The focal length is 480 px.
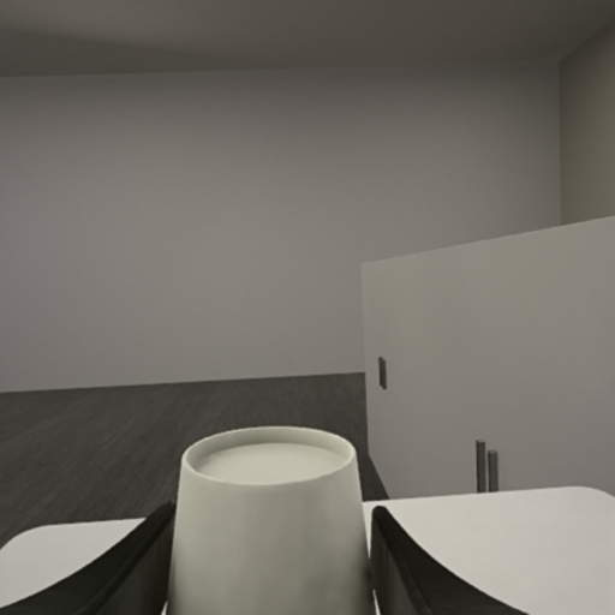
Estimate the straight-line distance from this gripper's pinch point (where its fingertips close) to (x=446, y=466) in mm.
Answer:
1240

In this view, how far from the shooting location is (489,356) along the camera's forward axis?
0.970 m

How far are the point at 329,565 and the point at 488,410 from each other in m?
0.951

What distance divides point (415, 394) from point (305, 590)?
4.960ft

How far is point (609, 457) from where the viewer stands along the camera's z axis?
2.015 feet

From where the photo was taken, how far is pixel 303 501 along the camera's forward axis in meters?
0.122

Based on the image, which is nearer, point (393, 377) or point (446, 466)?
point (446, 466)

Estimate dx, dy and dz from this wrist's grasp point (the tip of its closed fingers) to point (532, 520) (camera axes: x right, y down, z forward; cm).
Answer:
(22.7, 12.8, 29.9)

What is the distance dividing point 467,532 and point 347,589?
369 mm

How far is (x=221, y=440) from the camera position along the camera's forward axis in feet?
0.537

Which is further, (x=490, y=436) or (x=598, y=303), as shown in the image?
(x=490, y=436)

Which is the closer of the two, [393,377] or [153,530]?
[153,530]

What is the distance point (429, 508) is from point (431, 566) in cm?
40.9

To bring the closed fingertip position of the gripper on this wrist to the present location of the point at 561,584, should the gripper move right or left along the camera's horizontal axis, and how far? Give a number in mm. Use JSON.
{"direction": "right", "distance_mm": 205}

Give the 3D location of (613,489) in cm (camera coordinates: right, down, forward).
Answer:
(39.1, 23.3, 61.0)

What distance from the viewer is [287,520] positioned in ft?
0.395

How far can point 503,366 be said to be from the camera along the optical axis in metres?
0.906

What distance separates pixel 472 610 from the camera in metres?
0.097

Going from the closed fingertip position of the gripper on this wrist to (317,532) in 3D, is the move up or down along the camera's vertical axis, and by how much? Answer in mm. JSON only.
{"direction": "up", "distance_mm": 18}

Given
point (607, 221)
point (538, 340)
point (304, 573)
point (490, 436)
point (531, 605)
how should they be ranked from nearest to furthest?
point (304, 573), point (531, 605), point (607, 221), point (538, 340), point (490, 436)

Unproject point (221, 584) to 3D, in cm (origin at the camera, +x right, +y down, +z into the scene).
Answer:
(-2.2, 7.0, 12.0)

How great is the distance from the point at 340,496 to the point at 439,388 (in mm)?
1247

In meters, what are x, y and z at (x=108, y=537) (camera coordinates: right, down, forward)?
(-0.193, 0.223, 0.463)

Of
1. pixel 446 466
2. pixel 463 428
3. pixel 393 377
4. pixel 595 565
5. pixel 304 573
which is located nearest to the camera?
pixel 304 573

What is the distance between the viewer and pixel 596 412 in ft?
2.088

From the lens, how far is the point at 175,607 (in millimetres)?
130

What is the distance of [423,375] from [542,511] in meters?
0.995
